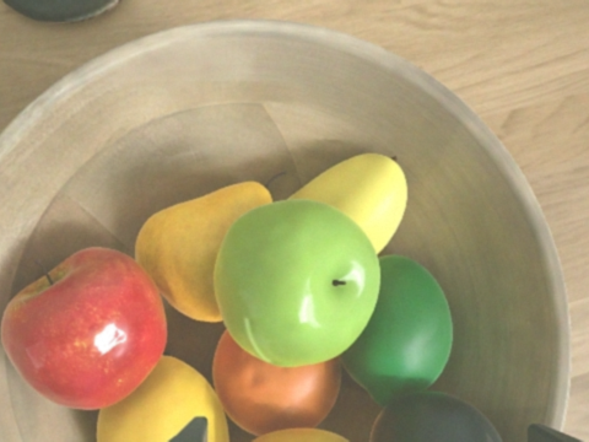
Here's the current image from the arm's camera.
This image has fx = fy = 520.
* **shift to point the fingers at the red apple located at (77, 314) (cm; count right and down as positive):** (-10.7, -2.5)
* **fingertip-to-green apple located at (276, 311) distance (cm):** 8.5
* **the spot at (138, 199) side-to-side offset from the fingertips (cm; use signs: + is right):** -9.9
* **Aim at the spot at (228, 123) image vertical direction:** up
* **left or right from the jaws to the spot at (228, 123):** left
